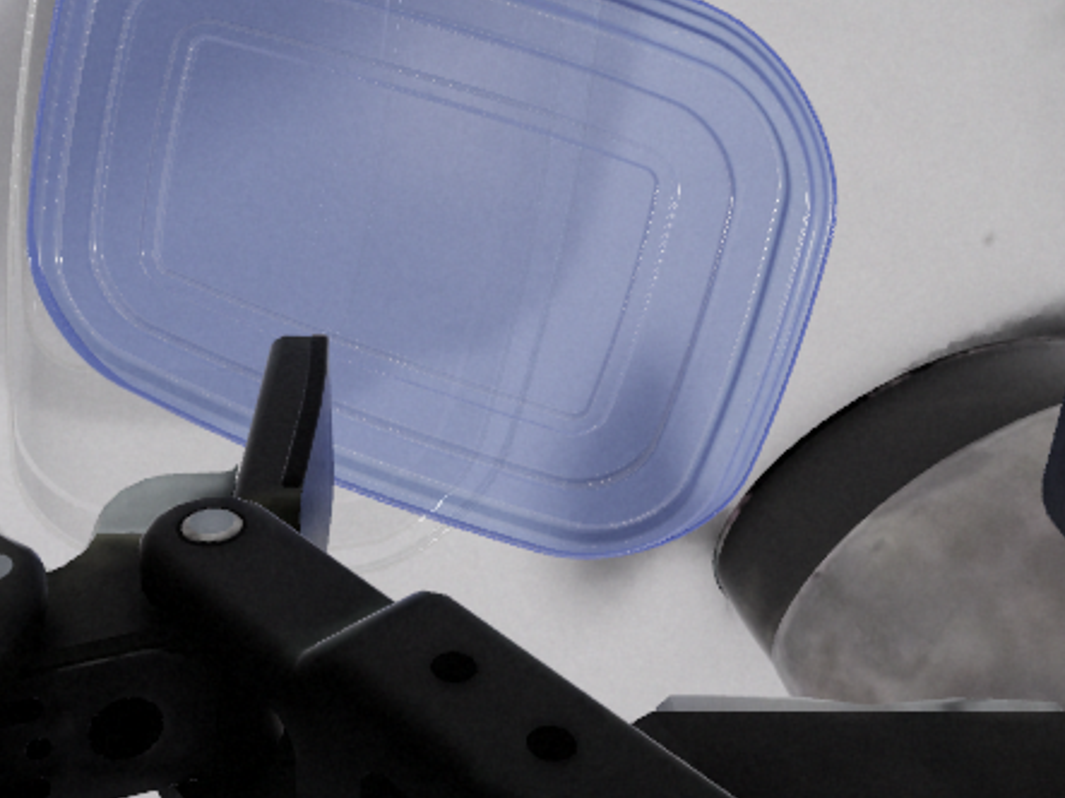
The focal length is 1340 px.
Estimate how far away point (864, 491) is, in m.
0.380
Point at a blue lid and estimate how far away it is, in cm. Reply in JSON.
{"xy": [607, 212], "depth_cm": 25.4}
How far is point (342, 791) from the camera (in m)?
0.091
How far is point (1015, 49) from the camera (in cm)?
38.2
